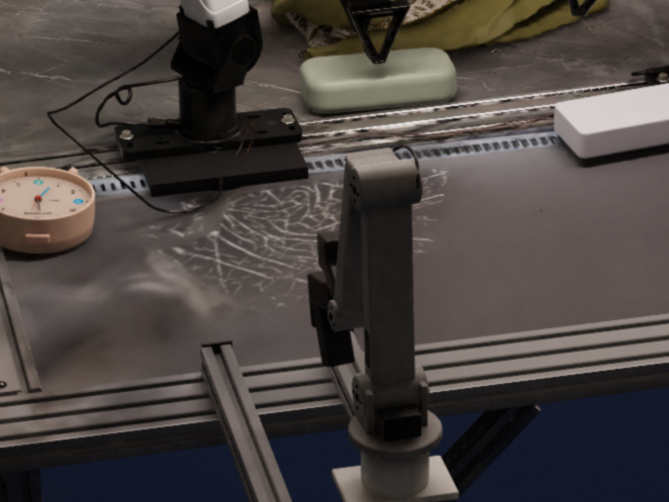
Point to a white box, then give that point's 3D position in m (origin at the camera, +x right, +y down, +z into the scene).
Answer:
[590,122], at (0.278, -0.139, 3.392)

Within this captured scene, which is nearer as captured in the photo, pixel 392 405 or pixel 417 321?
pixel 392 405

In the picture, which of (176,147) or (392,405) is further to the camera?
(176,147)

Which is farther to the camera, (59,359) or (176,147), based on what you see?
(176,147)

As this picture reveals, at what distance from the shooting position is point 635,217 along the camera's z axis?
3.295 metres

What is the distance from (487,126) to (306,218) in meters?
0.285

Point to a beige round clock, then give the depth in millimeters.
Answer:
[65, 209], 3250 millimeters

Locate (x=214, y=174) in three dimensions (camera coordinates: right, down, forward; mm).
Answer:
(-129, -83, 3360)

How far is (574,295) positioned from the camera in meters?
3.155

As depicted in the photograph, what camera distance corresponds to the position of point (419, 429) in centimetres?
269.4

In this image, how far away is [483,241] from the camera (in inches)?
128.11

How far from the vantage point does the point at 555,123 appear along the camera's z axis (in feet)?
11.274

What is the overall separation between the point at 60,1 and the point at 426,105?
0.532 meters

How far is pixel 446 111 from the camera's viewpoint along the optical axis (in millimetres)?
3509

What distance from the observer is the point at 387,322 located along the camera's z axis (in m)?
2.671

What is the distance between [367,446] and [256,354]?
394mm

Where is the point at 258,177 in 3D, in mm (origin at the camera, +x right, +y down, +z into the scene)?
(-82, -79, 3364)

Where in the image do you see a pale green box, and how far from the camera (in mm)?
(414,69), 3518 mm

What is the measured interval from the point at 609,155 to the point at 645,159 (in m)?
0.039

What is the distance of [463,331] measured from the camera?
10.152 feet
